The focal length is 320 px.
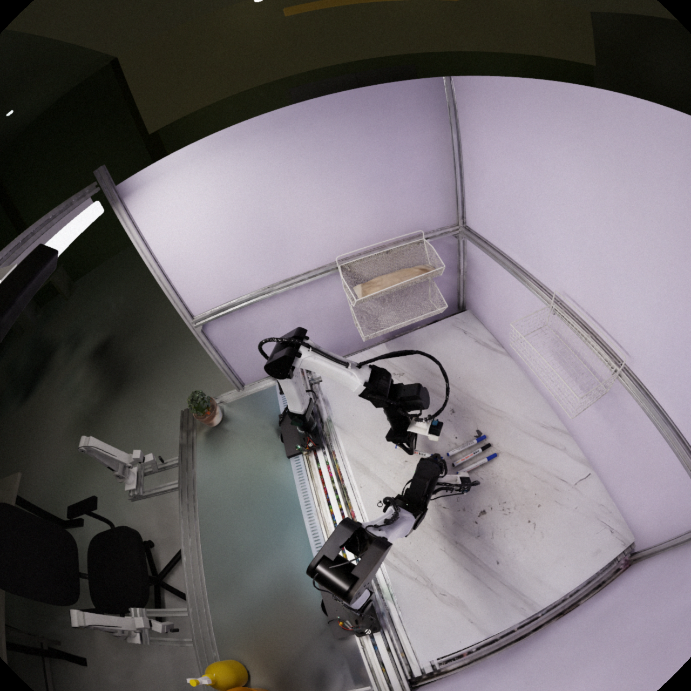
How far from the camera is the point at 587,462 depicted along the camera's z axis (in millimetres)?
742

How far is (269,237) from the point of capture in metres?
0.922

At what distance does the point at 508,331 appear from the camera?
41.54 inches

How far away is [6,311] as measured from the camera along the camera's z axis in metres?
0.194

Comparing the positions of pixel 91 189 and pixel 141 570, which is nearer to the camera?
pixel 91 189

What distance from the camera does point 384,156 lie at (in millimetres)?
832

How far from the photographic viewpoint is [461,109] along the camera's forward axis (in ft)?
2.376

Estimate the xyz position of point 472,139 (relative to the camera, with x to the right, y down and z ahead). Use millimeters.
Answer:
(377, -610, 763)

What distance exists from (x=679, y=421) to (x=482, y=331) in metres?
0.855

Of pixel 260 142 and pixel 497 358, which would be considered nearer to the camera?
pixel 260 142

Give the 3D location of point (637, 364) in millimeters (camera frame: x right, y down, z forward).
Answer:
(632, 41, 489)

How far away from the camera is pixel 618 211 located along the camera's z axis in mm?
414

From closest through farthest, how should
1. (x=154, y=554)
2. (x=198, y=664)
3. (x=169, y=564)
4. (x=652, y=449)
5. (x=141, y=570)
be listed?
1. (x=652, y=449)
2. (x=198, y=664)
3. (x=141, y=570)
4. (x=169, y=564)
5. (x=154, y=554)

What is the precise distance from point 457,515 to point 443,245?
914mm

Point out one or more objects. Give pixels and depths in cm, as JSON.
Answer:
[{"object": "yellow spray bottle", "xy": [237, 676], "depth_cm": 48.9}, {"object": "potted plant", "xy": [202, 404], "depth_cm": 111.2}, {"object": "mesh basket", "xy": [441, 309], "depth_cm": 109.0}, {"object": "white wire basket", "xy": [615, 347], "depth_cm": 51.9}]

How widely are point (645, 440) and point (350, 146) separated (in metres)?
1.089

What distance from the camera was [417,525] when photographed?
0.602 meters

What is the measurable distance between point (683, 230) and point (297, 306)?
3.637 feet
